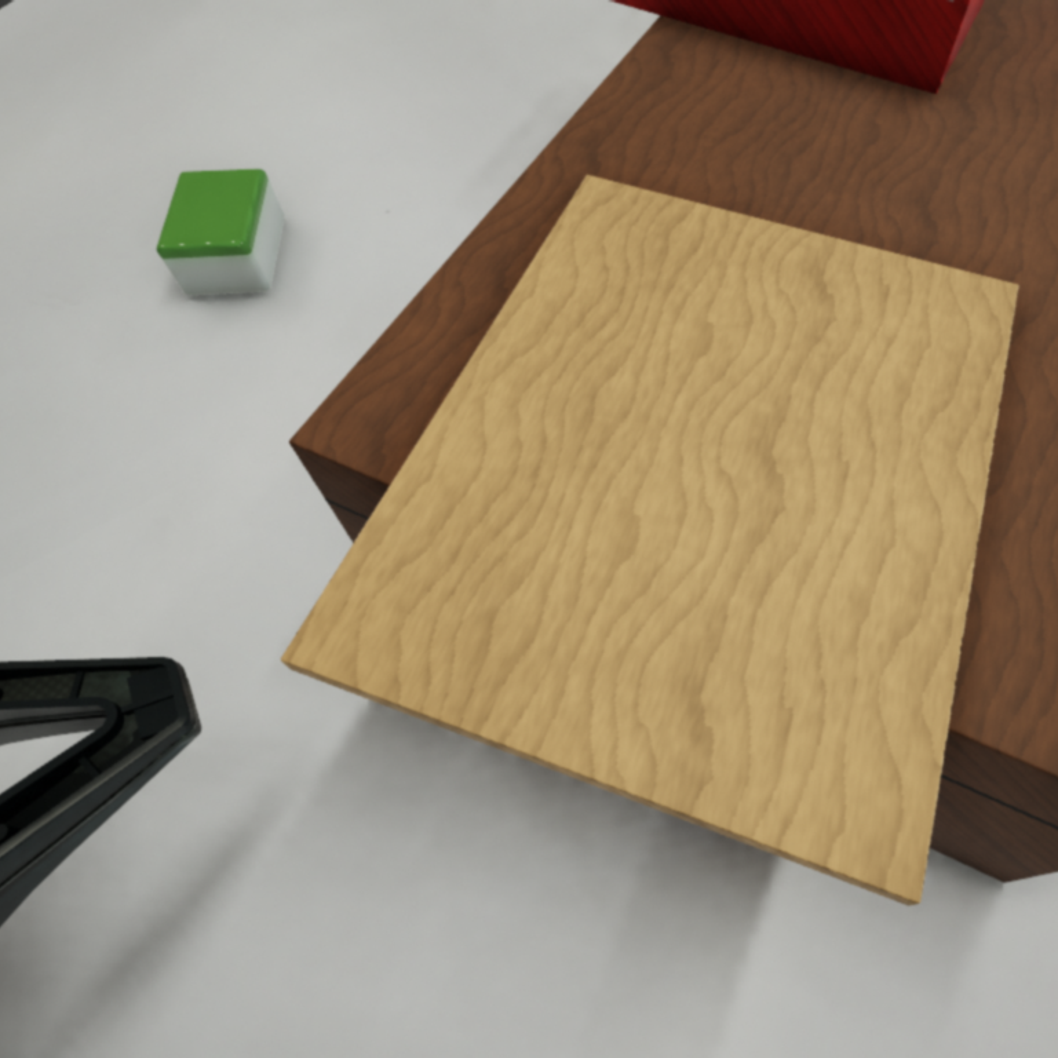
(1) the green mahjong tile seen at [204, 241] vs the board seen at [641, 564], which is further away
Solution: The green mahjong tile.
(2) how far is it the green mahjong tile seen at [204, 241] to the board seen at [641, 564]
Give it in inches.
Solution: About 10.5 in.
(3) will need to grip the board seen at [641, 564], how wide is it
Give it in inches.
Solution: About 5.2 in.
